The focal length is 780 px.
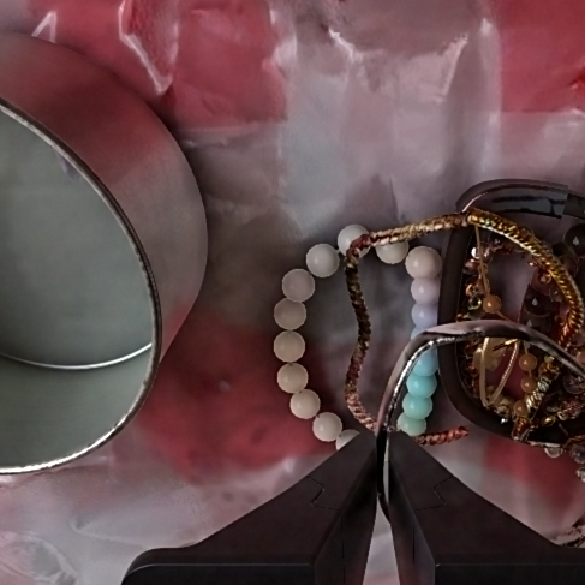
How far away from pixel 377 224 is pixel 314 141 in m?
0.028

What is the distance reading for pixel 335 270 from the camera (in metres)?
0.219

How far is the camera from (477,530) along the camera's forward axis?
0.116m

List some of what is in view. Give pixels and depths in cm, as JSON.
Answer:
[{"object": "beaded bracelet", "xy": [298, 286], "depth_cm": 21.8}, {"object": "braided bracelet", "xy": [507, 228], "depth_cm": 19.8}, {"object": "open metal tin", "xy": [18, 274], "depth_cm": 23.8}, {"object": "silver bangle", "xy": [409, 362], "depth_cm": 16.5}]

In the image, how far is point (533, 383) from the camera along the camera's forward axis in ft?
0.706

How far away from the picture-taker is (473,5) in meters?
0.192

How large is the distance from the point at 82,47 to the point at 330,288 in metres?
0.089

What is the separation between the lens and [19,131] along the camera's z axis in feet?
0.720

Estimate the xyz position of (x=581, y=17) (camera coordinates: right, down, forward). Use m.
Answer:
(0.069, -0.065, 0.186)

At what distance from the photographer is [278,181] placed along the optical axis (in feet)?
0.718

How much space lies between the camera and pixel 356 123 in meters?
0.205

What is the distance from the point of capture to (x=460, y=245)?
8.17 inches

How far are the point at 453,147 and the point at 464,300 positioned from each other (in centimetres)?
4.3

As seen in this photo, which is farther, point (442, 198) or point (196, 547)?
point (442, 198)

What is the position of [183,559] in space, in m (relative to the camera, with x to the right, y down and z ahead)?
(-0.016, 0.039, 0.112)

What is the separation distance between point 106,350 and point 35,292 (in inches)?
1.01
